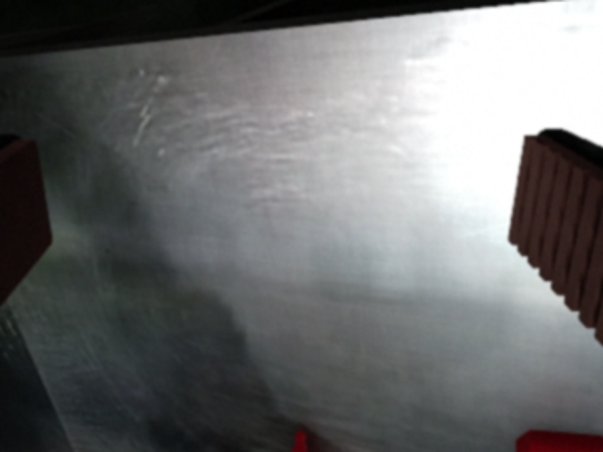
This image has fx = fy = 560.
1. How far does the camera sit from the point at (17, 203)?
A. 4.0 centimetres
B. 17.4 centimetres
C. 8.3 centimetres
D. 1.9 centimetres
C
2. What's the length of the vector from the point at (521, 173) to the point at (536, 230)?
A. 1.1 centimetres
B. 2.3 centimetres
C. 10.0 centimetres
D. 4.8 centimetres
A
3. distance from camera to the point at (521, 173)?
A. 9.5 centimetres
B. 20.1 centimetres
A
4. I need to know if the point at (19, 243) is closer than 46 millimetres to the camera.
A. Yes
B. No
B
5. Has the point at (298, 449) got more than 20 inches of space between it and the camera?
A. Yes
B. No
B
